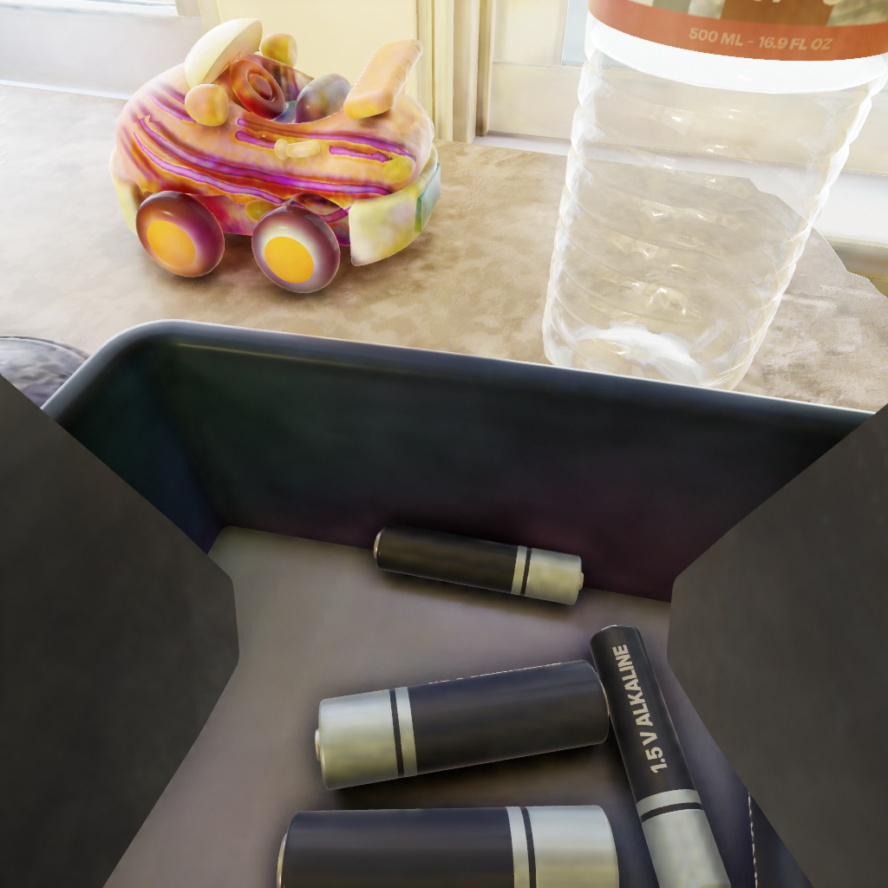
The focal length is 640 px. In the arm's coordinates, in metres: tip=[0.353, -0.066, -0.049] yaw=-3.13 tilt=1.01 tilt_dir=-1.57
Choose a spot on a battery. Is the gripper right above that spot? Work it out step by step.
Battery: at (442, 553)
Where the gripper would land: (447, 717)
Error right in the picture ~ -0.001 m
Error up in the picture ~ 0.035 m
Picture right, in the arm's axes = (cos(yaw), sin(yaw)) = (cos(-3.13), sin(-3.13)) = (-1.000, -0.012)
Picture up, in the arm's axes = (-sin(yaw), cos(yaw)) = (0.012, -1.000)
Move = error right * picture right + error up * picture up = -0.001 * (-1.000, -0.012) + 0.035 * (0.012, -1.000) = (0.001, -0.035) m
Target = tip + move = (0.353, -0.066) + (0.001, -0.035) = (0.354, -0.101) m
Distance to move = sqrt(0.001**2 + (-0.035)**2) = 0.035 m
Lined up (within 0.02 m)? 0.035 >= 0.02, so no
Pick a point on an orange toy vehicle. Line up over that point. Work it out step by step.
Orange toy vehicle: at (343, 176)
Where the gripper would land: (447, 717)
Error right in the picture ~ -0.034 m
Error up in the picture ~ 0.167 m
Picture right, in the arm's axes = (cos(yaw), sin(yaw)) = (cos(-3.13), sin(-3.13)) = (-1.000, -0.012)
Picture up, in the arm's axes = (-sin(yaw), cos(yaw)) = (0.012, -1.000)
Move = error right * picture right + error up * picture up = -0.034 * (-1.000, -0.012) + 0.167 * (0.012, -1.000) = (0.036, -0.167) m
Target = tip + move = (0.353, -0.066) + (0.036, -0.167) = (0.389, -0.233) m
Distance to move = sqrt(0.036**2 + (-0.167)**2) = 0.171 m
Lined up already (within 0.02 m)? 0.171 >= 0.02, so no
